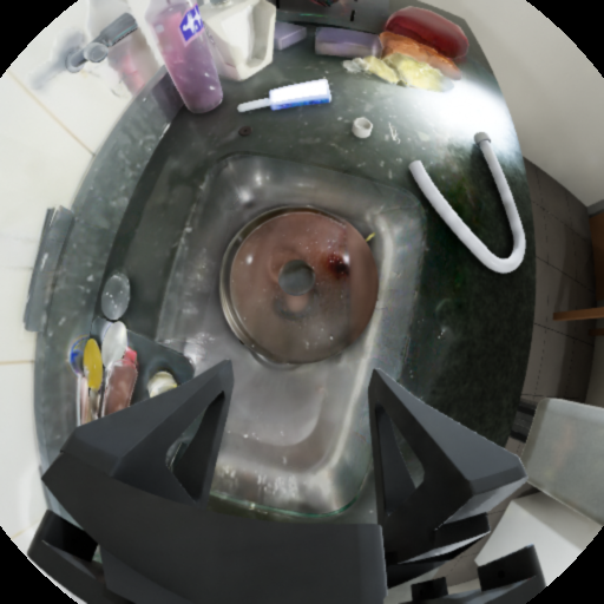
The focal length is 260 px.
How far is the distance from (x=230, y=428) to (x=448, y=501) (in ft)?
1.21

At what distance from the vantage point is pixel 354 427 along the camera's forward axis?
0.33 meters

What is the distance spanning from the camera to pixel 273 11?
202mm

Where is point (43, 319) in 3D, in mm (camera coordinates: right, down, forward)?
(-276, 18, 177)

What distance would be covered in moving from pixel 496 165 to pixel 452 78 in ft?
0.76

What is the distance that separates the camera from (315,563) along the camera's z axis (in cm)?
2.5

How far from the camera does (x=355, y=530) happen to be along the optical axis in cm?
3.0

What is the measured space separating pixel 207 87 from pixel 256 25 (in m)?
0.15

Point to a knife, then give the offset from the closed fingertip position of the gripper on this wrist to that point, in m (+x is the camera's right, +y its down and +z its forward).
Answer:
[123, 381], offset (-0.193, 0.053, 0.111)

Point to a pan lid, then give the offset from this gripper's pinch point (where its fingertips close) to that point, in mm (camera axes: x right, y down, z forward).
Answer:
(321,290), offset (26, -48, 225)

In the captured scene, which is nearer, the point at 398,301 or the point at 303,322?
the point at 398,301

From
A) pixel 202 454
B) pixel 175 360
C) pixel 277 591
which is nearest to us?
pixel 277 591

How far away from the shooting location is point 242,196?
36.5cm

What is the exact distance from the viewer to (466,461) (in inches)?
1.63

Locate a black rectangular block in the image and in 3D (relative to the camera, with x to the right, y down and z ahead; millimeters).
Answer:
(38, 303), at (-272, 2, 168)

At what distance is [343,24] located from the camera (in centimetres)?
31.4

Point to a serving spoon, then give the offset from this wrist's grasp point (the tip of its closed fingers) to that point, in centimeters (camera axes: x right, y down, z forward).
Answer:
(113, 343), offset (-22.2, 1.6, 13.3)

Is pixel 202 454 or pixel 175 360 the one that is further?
pixel 175 360

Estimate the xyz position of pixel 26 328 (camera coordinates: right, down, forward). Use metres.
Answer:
(-0.282, 0.027, 0.156)

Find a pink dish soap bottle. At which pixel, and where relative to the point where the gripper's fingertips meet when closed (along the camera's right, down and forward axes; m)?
[181,50], offset (-0.135, -0.315, 0.055)

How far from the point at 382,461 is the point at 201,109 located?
0.42m

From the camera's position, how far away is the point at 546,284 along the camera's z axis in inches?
46.85
